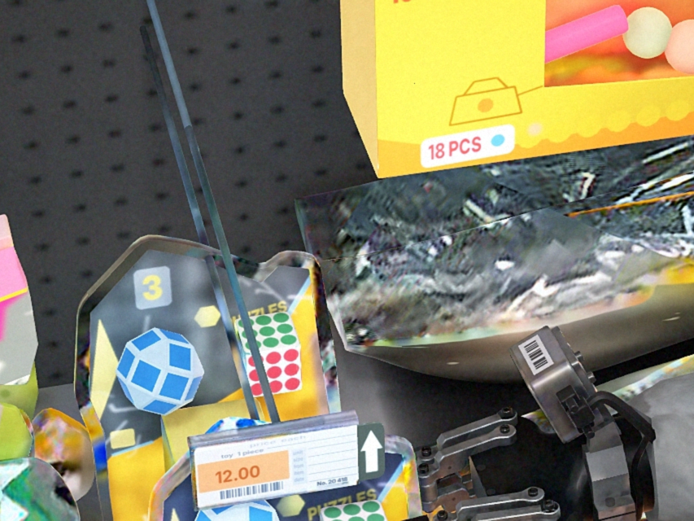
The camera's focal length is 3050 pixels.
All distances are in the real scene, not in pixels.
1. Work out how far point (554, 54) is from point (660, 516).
0.25 m
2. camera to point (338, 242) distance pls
1.82 m
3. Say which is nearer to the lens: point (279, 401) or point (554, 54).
point (554, 54)
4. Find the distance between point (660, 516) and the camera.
1.50 m
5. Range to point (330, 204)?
1.85 m
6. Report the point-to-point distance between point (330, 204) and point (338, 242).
0.04 m
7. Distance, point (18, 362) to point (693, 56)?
0.34 m
